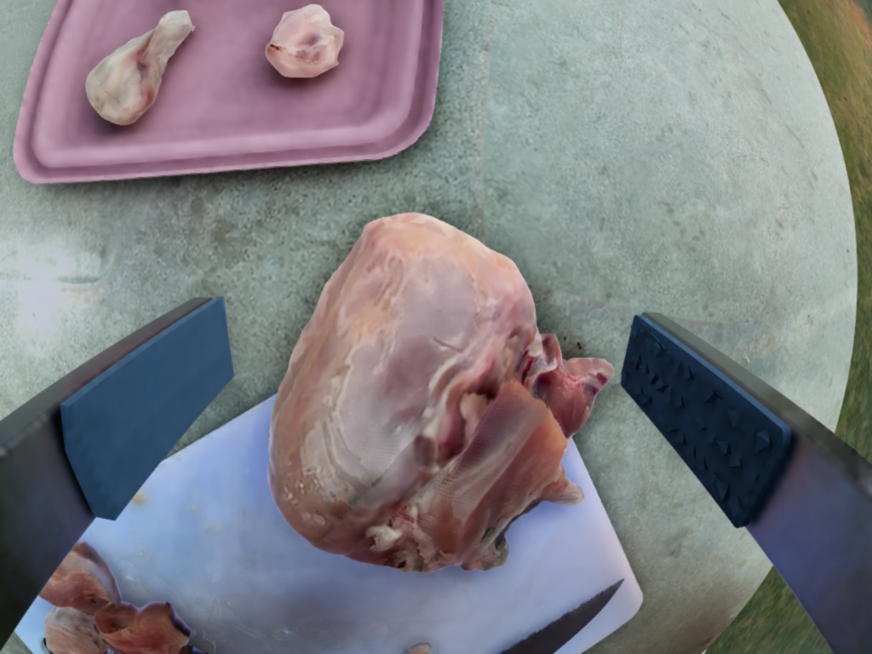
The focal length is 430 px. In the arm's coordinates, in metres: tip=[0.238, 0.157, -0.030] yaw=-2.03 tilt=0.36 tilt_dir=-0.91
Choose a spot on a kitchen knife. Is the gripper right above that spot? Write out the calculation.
Kitchen knife: pixel (539, 639)
Spot straight below the gripper: (417, 341)
Offset right in the image: about 0.064 m
Offset up in the image: about -0.137 m
Image right, in the arm's axes = (cos(yaw), sin(yaw)) = (cos(-2.03), sin(-2.03)) = (-0.443, -0.896)
Image up, in the arm's axes = (-sin(yaw), cos(yaw)) = (0.896, -0.443)
Move = offset right * image right + offset up * image up = 0.064 * (-0.443, -0.896) + (-0.137) * (0.896, -0.443) = (-0.151, 0.003) m
Target = tip + move = (0.238, 0.157) + (-0.151, 0.003) = (0.087, 0.160) m
Distance to move = sqrt((-0.151)^2 + 0.003^2) = 0.151 m
Lined up (within 0.02 m)? 0.151 >= 0.02, so no
